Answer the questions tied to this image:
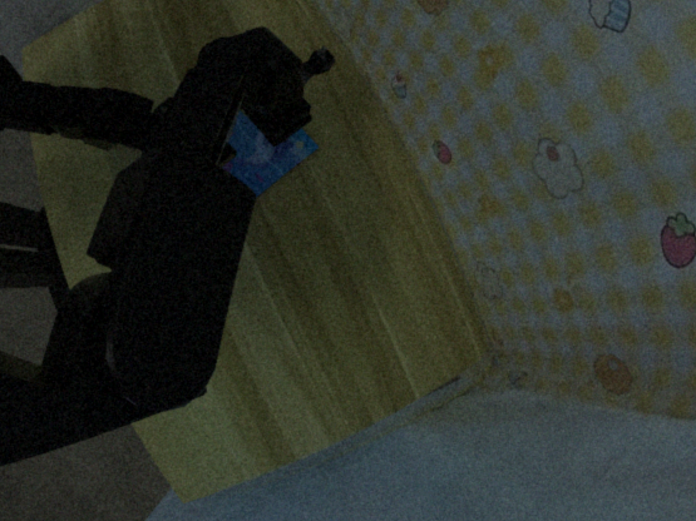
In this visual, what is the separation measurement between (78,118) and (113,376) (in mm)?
361

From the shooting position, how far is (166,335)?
180mm

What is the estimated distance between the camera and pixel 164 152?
0.634 ft

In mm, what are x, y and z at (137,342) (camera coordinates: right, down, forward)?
(-114, 45, 163)

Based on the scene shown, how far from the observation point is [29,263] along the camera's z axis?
1.455 ft

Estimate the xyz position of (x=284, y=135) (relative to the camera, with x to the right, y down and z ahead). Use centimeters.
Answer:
(-8.1, -16.3, 43.2)

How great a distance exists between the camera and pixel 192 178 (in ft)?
0.67

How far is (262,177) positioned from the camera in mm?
514

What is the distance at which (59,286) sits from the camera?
60.3cm

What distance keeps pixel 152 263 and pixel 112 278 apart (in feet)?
0.08

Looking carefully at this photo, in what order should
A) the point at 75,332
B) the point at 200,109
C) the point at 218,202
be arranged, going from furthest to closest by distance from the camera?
the point at 200,109
the point at 218,202
the point at 75,332

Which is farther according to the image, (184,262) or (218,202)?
(218,202)

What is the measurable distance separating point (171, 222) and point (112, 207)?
0.07m

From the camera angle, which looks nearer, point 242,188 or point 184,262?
point 184,262

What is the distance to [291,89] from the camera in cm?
35.8

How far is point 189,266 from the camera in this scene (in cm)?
19.9

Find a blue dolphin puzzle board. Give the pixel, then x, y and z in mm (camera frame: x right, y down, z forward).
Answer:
(297, 159), at (-76, -156, 525)

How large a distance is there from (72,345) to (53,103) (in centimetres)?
35.0
